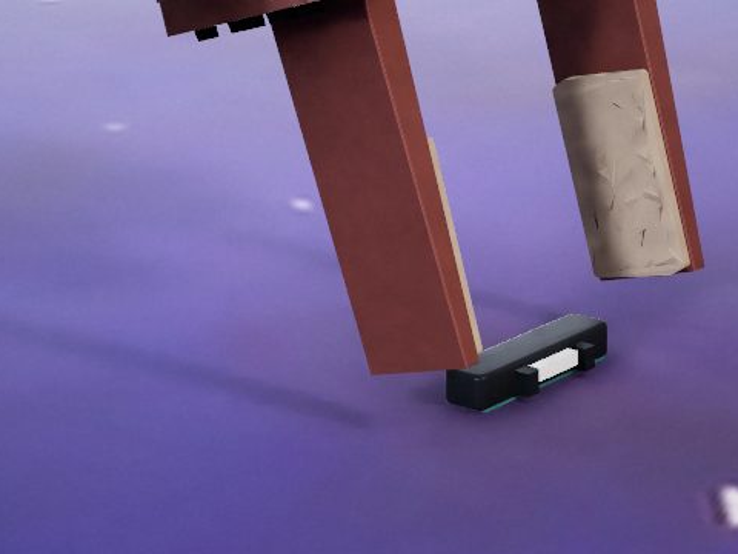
**Question:** Depth reading at the spot at pixel [412, 174]? In inches, please. No need to be exact.
**Answer:** Around 15 inches.

**Question:** distance from camera to the black bar located at [580, 347]? In inches, please. No need to be exact.
**Answer:** Around 17 inches.

**Question:** quick check: the spot at pixel [660, 248] or the spot at pixel [205, 23] closer to cam?
**Answer:** The spot at pixel [205, 23].

**Question:** Report the depth value at the spot at pixel [601, 183]. In inches, please. No need to be exact.
**Answer:** Around 18 inches.

**Question:** Guess how far the spot at pixel [586, 8] is from the lens. In inches, please. No need to be exact.
**Answer:** Around 17 inches.

**Question:** Not the pixel distance, the real one: how far is the black bar located at [580, 347] from the spot at pixel [389, 313]? In inches, please. No need to be exact.
**Answer:** Around 2 inches.

**Question:** Please report the distance between the lens and the spot at pixel [389, 313]. In inches, please. No need to be exact.
**Answer:** Around 16 inches.

